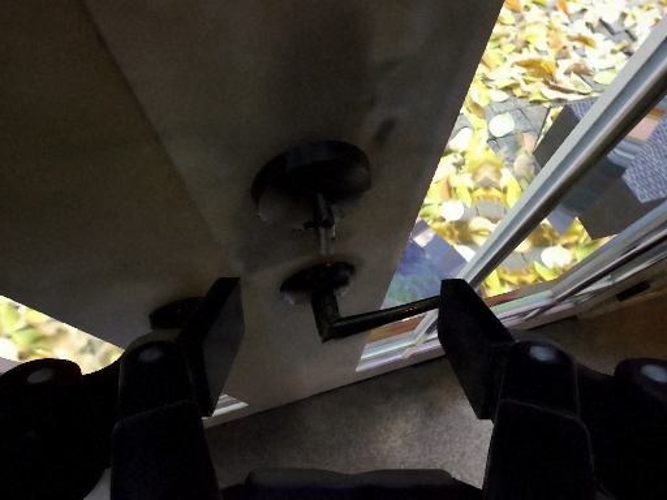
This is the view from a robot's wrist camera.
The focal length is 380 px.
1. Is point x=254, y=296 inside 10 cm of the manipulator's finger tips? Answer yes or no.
No
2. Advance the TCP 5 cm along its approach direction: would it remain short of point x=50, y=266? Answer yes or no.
Yes
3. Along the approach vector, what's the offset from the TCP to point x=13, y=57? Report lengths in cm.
1.1 cm forward.
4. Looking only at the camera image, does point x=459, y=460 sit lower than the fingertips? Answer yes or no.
Yes.
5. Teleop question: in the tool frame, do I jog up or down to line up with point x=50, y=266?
Shift down.
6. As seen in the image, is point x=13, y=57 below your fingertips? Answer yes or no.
No.
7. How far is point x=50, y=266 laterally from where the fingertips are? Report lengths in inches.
Roughly 6.1 in left for point x=50, y=266.
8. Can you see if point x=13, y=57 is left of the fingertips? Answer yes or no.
Yes
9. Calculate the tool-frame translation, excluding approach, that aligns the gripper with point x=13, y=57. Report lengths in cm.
Move 9.7 cm left and 7.3 cm up.
